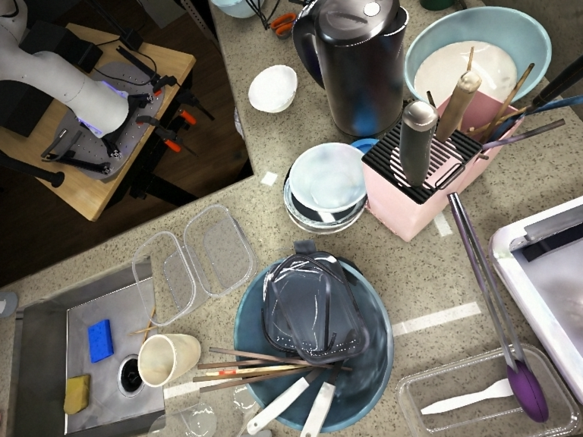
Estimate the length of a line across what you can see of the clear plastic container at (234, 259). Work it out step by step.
Physical span ≈ 12.9 cm
Opposite edges: (192, 263), (245, 235)
Span in pixels = sqrt((245 - 192)^2 + (263 - 235)^2) = 60 px
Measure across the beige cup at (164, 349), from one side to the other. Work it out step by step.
Physical span ≈ 9.1 cm
Opposite edges: (156, 334), (178, 376)
Span in pixels = sqrt((178 - 156)^2 + (376 - 334)^2) = 47 px
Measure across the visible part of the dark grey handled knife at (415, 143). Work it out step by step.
Physical span ≈ 2.5 cm
Opposite edges: (400, 141), (430, 146)
Span in pixels = sqrt((430 - 400)^2 + (146 - 141)^2) = 30 px
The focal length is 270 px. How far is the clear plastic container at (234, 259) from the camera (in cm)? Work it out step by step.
Depth = focal length * physical span / span in pixels = 270 * 12.9 / 60 = 58.0 cm
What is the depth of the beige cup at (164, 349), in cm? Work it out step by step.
Depth = focal length * physical span / span in pixels = 270 * 9.1 / 47 = 52.3 cm
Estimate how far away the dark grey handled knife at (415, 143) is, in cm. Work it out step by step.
Depth = focal length * physical span / span in pixels = 270 * 2.5 / 30 = 22.5 cm
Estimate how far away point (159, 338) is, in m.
0.56
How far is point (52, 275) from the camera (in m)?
0.82
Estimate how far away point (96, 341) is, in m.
0.88
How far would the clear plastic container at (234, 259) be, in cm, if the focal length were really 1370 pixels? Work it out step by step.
Depth = focal length * physical span / span in pixels = 1370 * 12.9 / 60 = 294.6 cm
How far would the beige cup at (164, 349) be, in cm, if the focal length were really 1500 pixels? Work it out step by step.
Depth = focal length * physical span / span in pixels = 1500 * 9.1 / 47 = 290.4 cm
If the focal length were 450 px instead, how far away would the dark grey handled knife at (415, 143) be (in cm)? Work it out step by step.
Depth = focal length * physical span / span in pixels = 450 * 2.5 / 30 = 37.5 cm
